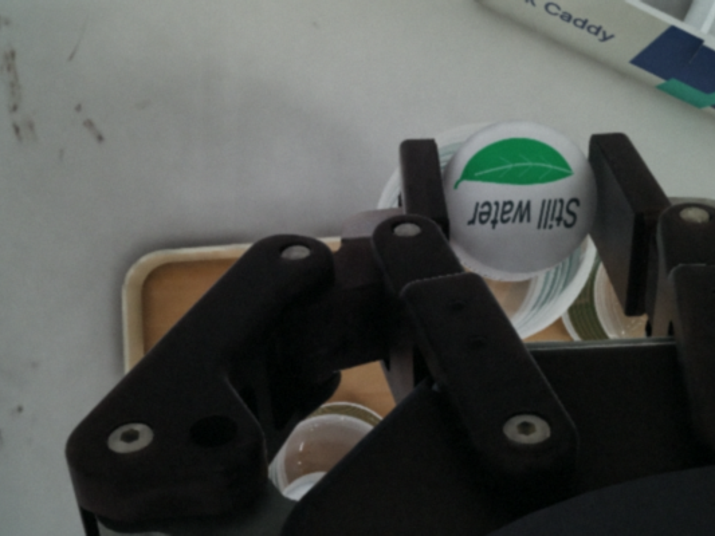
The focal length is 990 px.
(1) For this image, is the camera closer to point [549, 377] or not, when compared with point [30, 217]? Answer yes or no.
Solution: yes
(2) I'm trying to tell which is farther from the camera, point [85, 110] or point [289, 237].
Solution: point [85, 110]
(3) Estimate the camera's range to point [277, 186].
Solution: about 52.2cm
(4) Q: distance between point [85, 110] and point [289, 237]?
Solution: about 39.6cm
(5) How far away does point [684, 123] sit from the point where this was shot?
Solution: about 51.8cm
